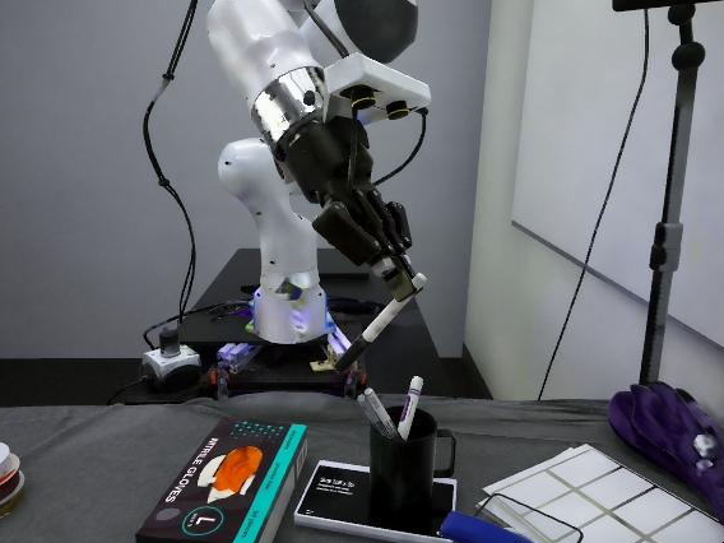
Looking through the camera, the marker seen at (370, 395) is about 59.2 centimetres away.
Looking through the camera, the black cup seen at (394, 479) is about 64.5 centimetres away.
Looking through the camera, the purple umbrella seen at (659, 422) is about 77.8 centimetres away.
